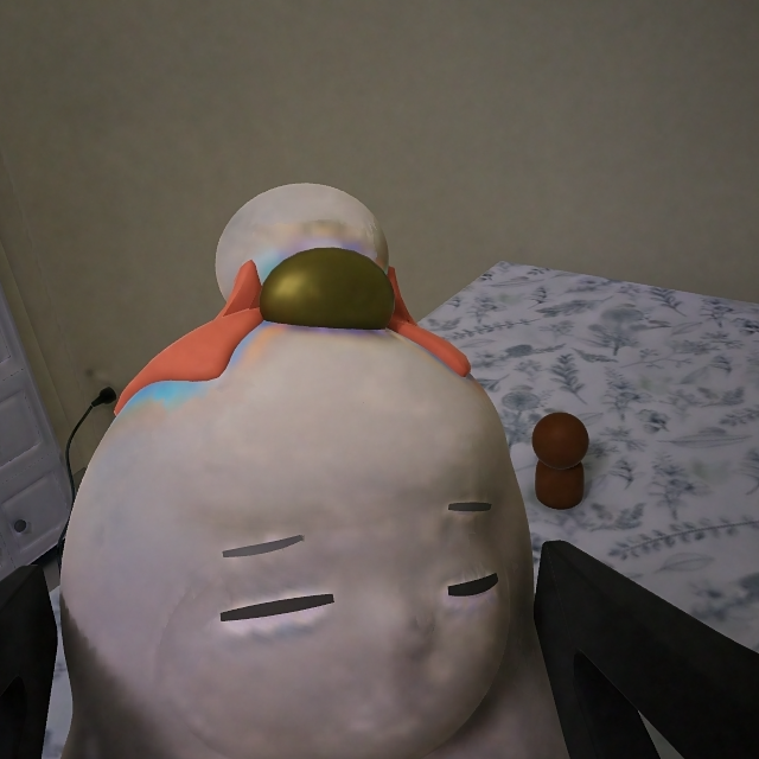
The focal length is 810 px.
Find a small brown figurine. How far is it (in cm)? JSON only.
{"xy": [552, 488], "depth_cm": 53.7}
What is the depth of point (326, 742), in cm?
8.8
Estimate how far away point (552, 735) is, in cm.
11.0
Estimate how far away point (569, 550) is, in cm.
10.3
